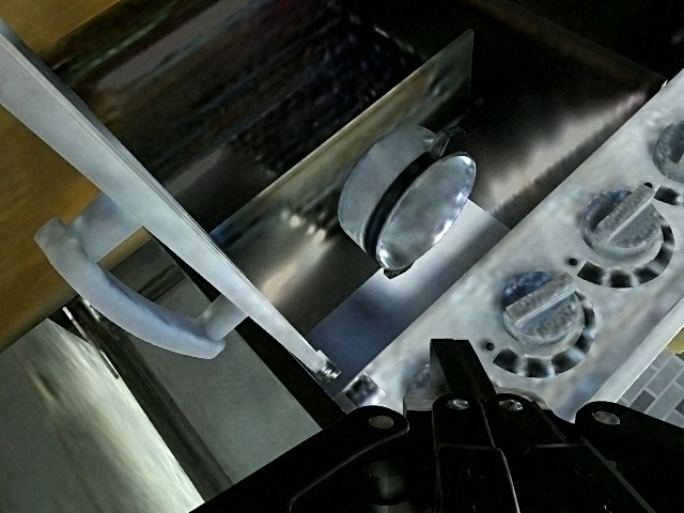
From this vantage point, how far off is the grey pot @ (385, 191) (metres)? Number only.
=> 0.436
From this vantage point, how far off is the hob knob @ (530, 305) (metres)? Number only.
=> 0.281
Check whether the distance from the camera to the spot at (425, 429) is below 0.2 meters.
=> Yes
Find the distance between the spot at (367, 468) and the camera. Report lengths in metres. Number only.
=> 0.116
